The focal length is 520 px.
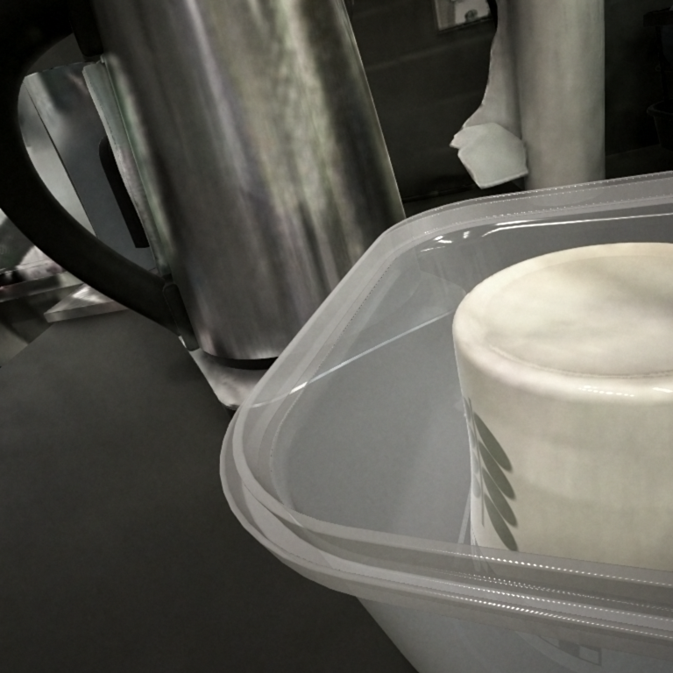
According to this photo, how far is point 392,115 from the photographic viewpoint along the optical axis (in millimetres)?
551

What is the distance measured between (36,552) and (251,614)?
11.7 cm

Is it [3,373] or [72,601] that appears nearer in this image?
[72,601]

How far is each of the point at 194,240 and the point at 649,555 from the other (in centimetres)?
22.8

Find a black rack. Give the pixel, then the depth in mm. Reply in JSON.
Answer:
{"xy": [656, 20], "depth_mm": 437}

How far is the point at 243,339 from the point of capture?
0.918 ft

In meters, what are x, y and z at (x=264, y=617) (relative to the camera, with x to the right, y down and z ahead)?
(-0.024, 0.094, 0.174)

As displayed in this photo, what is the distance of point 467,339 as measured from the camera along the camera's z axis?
122mm

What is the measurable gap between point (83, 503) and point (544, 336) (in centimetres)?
23.2

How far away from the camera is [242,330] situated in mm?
277

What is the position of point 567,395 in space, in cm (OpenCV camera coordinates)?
(4.4, 1.1, 9.9)

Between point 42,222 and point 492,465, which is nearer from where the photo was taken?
point 492,465

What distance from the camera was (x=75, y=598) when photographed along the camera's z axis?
7.90 inches

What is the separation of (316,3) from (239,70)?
50 millimetres

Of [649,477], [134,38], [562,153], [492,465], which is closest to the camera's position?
[649,477]

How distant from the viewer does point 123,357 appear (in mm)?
399

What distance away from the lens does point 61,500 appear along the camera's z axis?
0.258 meters

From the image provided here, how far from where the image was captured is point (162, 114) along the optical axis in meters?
0.238
